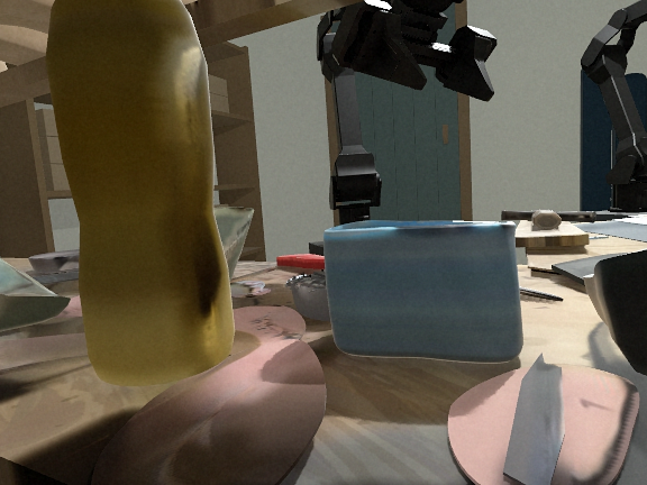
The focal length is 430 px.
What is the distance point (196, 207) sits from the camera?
22.8 cm

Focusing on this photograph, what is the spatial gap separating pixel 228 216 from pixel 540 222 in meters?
0.409

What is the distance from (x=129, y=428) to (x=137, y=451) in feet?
0.078

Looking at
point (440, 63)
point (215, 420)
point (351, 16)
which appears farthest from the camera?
point (440, 63)

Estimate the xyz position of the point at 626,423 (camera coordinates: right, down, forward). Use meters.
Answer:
(0.115, 0.069, 0.170)

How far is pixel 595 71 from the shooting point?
101.0 centimetres

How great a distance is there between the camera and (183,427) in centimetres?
17.5

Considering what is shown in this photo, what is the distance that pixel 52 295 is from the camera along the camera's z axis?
35.5 centimetres

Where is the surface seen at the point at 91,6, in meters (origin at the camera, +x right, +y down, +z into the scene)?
(-0.109, -0.111, 0.193)

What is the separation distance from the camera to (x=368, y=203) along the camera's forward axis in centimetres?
76.3

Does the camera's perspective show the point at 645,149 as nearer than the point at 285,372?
No

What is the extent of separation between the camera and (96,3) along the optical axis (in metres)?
0.194

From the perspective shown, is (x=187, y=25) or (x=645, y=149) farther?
(x=645, y=149)

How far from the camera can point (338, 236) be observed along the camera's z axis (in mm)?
240

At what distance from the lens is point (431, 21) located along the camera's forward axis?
457 millimetres

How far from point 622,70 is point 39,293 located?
1202 millimetres

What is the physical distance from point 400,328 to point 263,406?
89 millimetres
